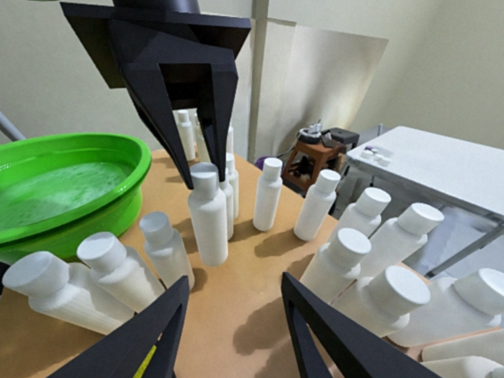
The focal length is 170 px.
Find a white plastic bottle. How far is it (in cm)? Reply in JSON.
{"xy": [211, 216], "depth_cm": 15.3}
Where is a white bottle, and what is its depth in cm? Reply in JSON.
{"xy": [339, 270], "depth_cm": 14.9}
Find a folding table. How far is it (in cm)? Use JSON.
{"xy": [439, 179], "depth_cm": 83.5}
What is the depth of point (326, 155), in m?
1.312
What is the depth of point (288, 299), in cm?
9.3
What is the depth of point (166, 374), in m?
0.074
